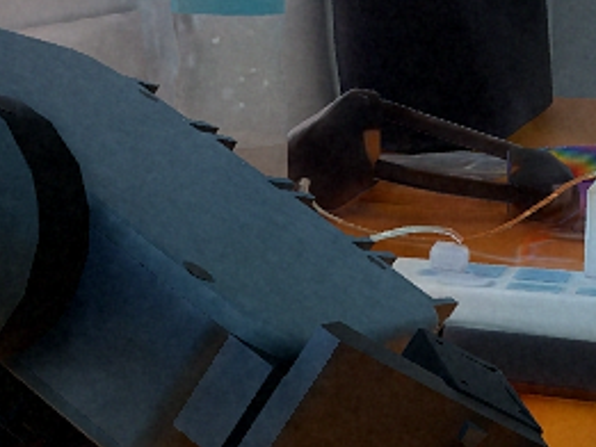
Input: Please report the distance between the lens and pixel column 382, row 64.
Output: Around 1321 millimetres.
Input: Estimate the true distance between the black upright panel @ column 478, row 21 and pixel column 382, row 64.
Output: Roughly 180 millimetres.
Input: Which one's nearer, pixel column 373, row 281 or the black upright panel @ column 478, row 21?
Output: Pixel column 373, row 281 is the nearer one.
